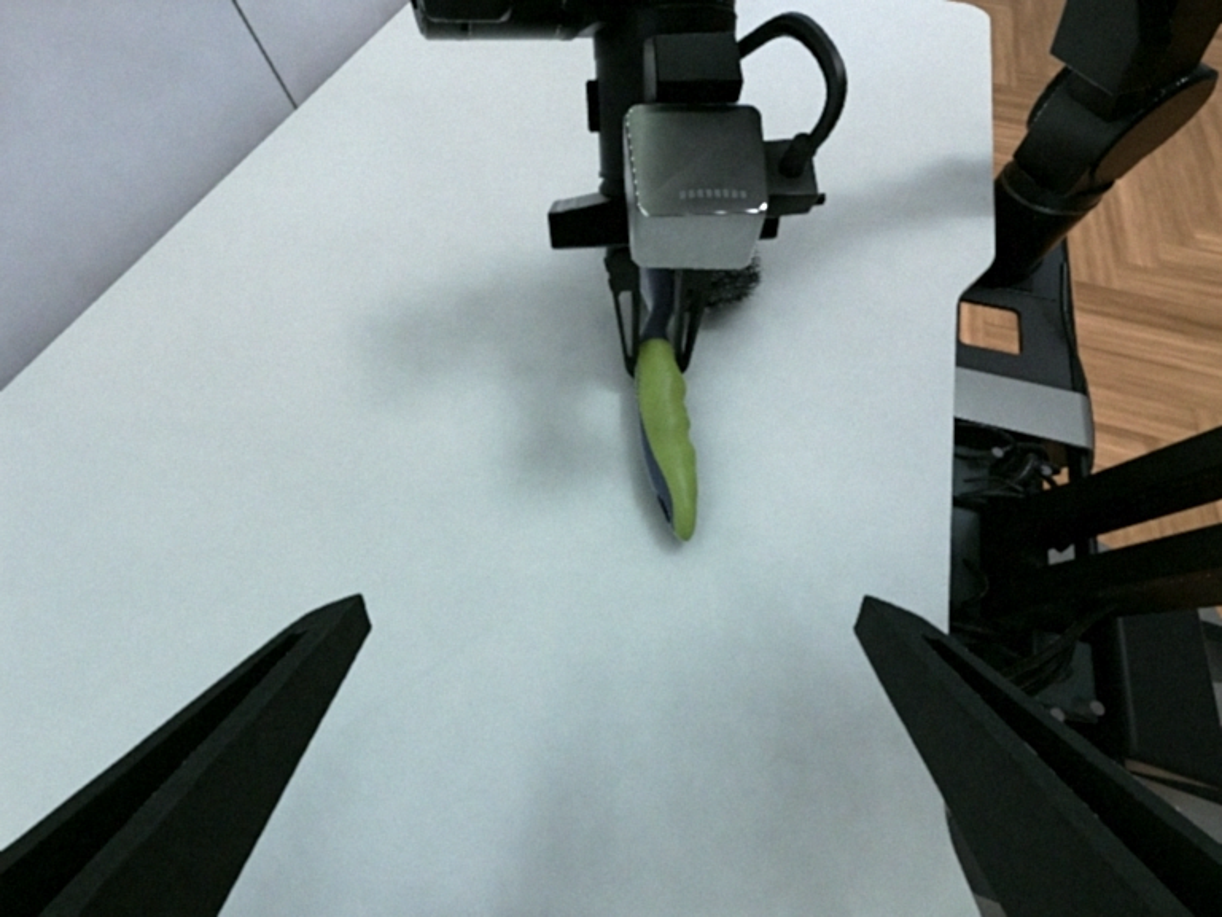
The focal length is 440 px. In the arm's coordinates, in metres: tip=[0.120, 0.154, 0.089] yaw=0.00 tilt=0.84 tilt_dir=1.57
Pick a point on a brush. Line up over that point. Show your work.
Brush: pixel (664, 419)
Where the gripper would land: (612, 641)
Error right in the picture ~ 0.029 m
Error up in the picture ~ 0.109 m
Picture right, in the arm's axes = (cos(yaw), sin(yaw)) = (cos(0.00), sin(0.00)) = (1.000, 0.000)
Picture up, in the arm's axes = (-sin(yaw), cos(yaw)) = (0.000, 1.000)
Move = error right * picture right + error up * picture up = 0.029 * (1.000, 0.000) + 0.109 * (0.000, 1.000) = (0.029, 0.109) m
Target = tip + move = (0.120, 0.154) + (0.029, 0.109) = (0.149, 0.263) m
Length of the move = sqrt(0.029**2 + 0.109**2) = 0.113 m
Lined up already (within 0.02 m)? 0.113 >= 0.02, so no
